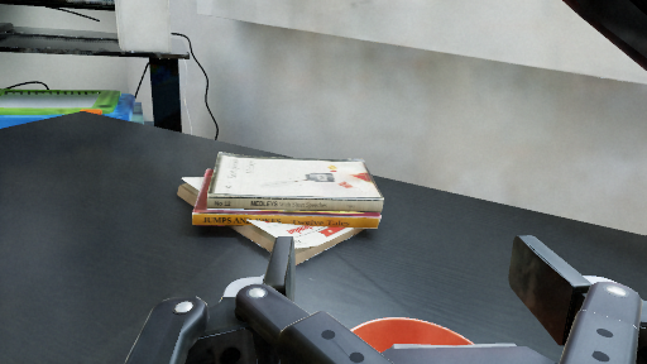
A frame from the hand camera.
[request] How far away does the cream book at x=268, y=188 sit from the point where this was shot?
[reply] 16.4 in
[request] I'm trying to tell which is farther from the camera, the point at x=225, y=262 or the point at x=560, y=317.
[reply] the point at x=225, y=262
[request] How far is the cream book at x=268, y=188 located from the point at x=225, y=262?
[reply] 3.5 in
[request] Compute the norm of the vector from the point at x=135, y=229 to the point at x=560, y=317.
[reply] 14.7 in
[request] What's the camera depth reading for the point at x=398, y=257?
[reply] 15.5 in
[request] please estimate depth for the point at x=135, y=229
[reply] 15.7 in
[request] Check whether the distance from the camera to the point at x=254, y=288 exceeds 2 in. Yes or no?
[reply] yes
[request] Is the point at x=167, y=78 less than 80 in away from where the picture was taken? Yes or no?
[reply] yes
